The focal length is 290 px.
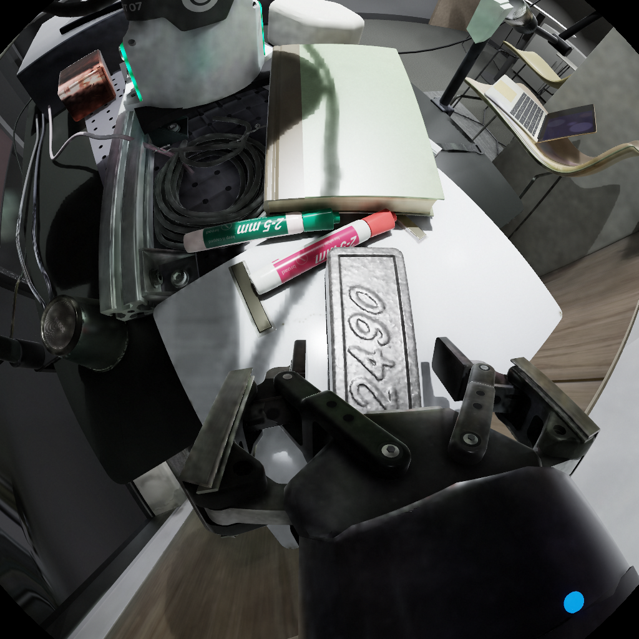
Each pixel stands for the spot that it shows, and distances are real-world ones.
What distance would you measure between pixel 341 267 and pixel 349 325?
0.039 metres

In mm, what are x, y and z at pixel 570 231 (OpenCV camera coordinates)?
(1123, -396, 891)

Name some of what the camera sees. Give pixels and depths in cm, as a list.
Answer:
- metal cup [97, 341]: 17.7 cm
- open laptop [535, 125]: 57.7 cm
- dark grey cable coil [241, 144]: 23.3 cm
- green book [326, 125]: 19.7 cm
- beige chair [570, 157]: 59.7 cm

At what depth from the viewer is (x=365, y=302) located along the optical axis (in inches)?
6.66

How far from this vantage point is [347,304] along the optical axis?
0.554 ft

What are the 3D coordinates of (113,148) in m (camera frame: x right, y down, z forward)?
(-0.205, -0.171, 0.197)

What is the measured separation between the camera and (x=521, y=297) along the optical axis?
204mm

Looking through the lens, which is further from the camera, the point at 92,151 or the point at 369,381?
the point at 92,151

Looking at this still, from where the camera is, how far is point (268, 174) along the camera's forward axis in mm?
192

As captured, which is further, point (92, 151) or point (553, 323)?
point (92, 151)

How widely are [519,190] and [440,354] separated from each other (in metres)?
1.416

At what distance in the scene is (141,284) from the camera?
7.25 inches

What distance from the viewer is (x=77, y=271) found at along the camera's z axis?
0.219 m

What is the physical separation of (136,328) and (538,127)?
1125mm

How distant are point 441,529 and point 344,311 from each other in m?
0.139

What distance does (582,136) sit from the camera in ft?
1.962

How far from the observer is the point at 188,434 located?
0.698 feet

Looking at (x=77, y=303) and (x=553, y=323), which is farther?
(x=553, y=323)
